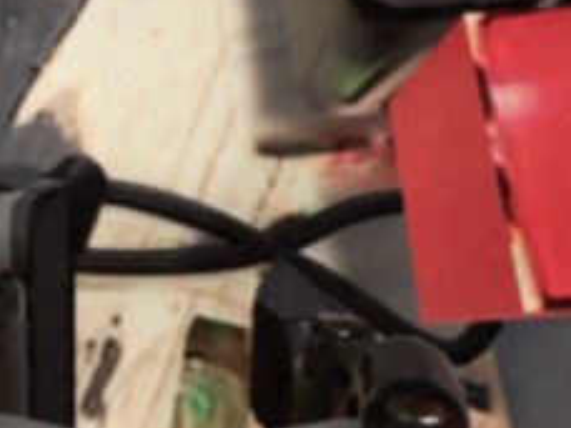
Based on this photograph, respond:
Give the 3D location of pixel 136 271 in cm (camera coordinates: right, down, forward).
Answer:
(-3.8, 1.5, 20.3)

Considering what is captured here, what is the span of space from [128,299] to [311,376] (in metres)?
0.108

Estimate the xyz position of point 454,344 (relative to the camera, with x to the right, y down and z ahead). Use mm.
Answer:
(41, 31, 212)

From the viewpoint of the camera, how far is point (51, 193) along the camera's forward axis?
0.407ft

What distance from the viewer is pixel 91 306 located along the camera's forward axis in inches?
8.10

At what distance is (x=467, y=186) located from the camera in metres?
0.144

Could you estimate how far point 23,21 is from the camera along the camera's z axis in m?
0.217

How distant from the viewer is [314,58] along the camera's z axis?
0.180 metres

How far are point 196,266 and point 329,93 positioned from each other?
55 mm

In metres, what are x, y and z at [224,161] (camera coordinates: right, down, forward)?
(-0.017, -0.014, 0.218)

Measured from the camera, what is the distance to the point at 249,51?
0.225 m

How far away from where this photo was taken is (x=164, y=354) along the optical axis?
20.7 centimetres

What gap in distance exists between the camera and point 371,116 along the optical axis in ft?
0.746

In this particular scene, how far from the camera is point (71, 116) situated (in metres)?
0.214

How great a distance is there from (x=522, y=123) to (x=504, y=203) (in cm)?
1.4

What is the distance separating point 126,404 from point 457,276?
0.308 feet
